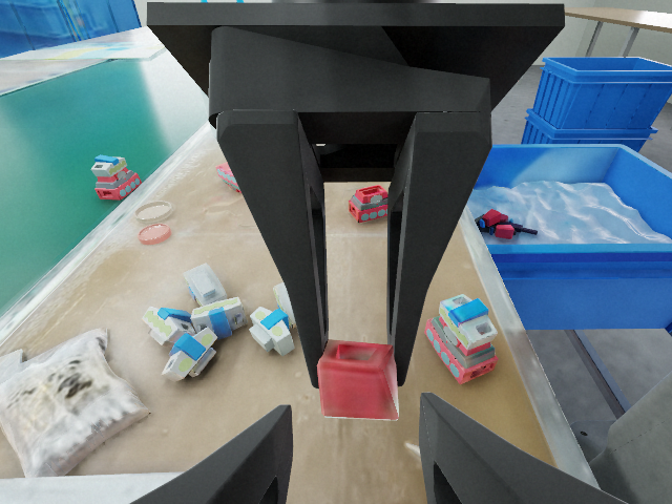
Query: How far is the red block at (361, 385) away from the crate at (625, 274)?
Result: Around 63 centimeters, point to point.
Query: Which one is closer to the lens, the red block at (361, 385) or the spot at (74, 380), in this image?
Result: The red block at (361, 385), by the look of it.
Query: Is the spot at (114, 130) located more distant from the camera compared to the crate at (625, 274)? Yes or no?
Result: Yes
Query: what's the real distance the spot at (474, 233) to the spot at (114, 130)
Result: I'd say 69 centimeters.
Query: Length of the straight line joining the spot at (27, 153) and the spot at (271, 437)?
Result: Around 75 centimeters, point to point.
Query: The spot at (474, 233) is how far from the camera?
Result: That's 36 centimeters.
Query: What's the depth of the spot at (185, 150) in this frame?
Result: Around 56 centimeters.
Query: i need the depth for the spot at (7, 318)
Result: The depth is 29 centimeters.
